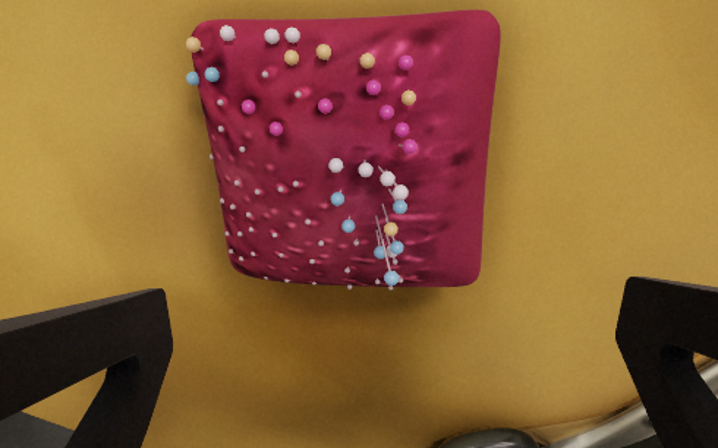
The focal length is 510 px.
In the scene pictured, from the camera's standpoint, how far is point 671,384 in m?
0.084

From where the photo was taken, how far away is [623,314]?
9.8cm

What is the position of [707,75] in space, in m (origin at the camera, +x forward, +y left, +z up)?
(0.159, -0.109, 0.047)

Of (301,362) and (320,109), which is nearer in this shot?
(320,109)

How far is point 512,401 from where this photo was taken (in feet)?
0.816

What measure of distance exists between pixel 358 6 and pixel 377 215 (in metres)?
0.061

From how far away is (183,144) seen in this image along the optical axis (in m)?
0.172

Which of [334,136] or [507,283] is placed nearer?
[334,136]

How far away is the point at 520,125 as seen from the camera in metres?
0.168

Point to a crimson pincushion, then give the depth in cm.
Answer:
(304, 109), 12.9 cm

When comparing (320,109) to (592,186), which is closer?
(320,109)

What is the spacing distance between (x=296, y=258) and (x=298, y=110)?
0.154 feet

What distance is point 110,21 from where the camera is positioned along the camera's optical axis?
15.0 cm

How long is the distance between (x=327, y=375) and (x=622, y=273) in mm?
135

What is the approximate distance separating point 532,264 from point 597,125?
0.060m

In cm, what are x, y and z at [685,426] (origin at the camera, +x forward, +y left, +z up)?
(8.0, -5.1, -3.2)

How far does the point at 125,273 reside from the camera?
20.3 centimetres

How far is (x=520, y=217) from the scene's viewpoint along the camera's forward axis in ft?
0.619
